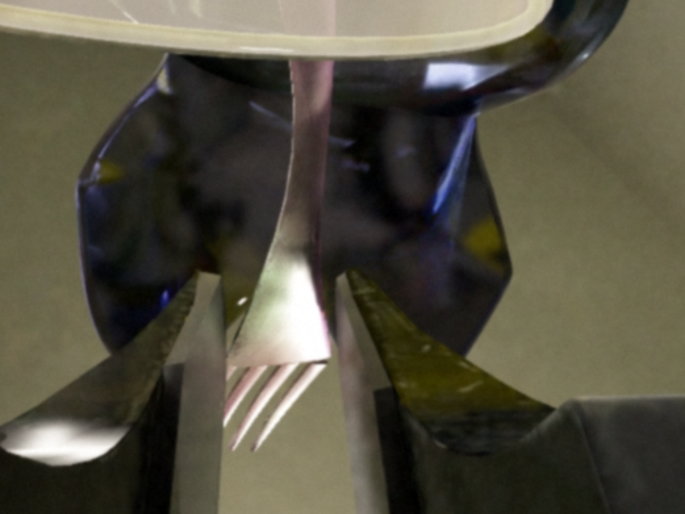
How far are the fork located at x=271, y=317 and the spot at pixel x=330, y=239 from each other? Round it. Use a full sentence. distance from the fork located at x=271, y=317 to the spot at pixel x=330, y=239 is roughly 27 centimetres
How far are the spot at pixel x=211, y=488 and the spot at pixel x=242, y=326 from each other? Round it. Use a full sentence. distance from the spot at pixel x=211, y=488 to the spot at pixel x=242, y=326 is roughly 3 centimetres
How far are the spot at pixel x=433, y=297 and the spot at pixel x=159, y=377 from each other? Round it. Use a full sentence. distance from the spot at pixel x=433, y=297 to the spot at pixel x=159, y=377 is roughly 32 centimetres
